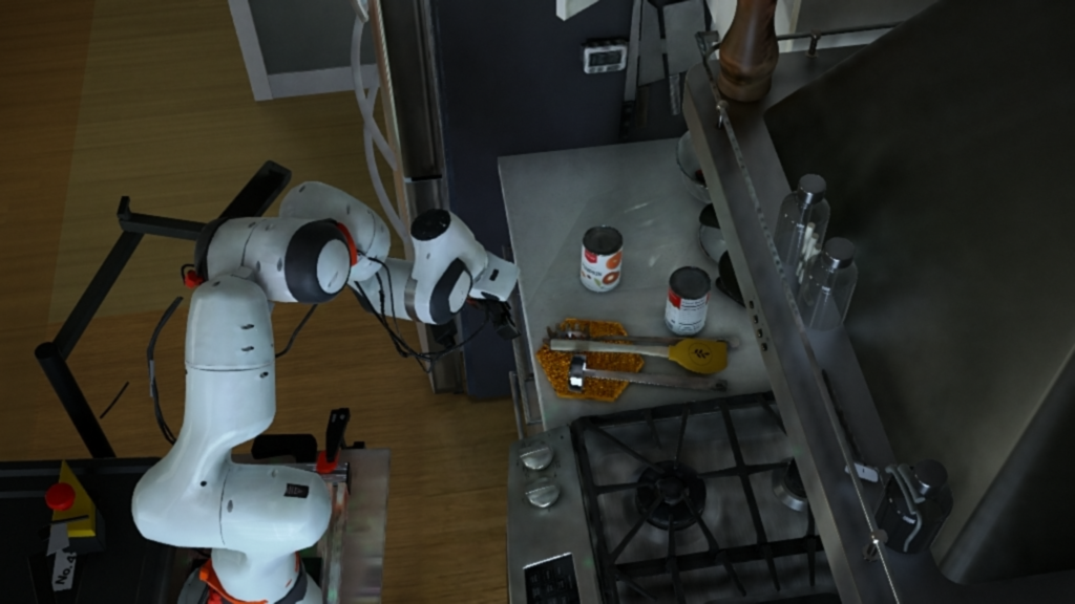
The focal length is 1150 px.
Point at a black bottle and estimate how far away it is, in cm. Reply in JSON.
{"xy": [899, 505], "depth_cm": 92.5}
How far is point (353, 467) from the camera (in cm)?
197.0
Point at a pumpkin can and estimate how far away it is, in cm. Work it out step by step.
Pixel: (599, 254)
Edges: (598, 292), (604, 225)
Size in the image = √((604 − 598)² + (292 − 225)²) = 67 px
Actual size ≈ 13.0 cm
Depth = focal length × actual size ÷ size in the image = 1150 × 13.0 ÷ 67 = 223.1 cm
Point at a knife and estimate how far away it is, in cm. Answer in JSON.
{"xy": [622, 133], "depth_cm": 236.4}
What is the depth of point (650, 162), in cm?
237.9
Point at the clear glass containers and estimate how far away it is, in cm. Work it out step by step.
Pixel: (800, 245)
Edges: (776, 221), (824, 233)
Size in the image = √((824 − 776)² + (233 − 221)²) = 49 px
Actual size ≈ 4.8 cm
Depth = focal length × actual size ÷ size in the image = 1150 × 4.8 ÷ 49 = 112.7 cm
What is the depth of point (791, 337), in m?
1.103
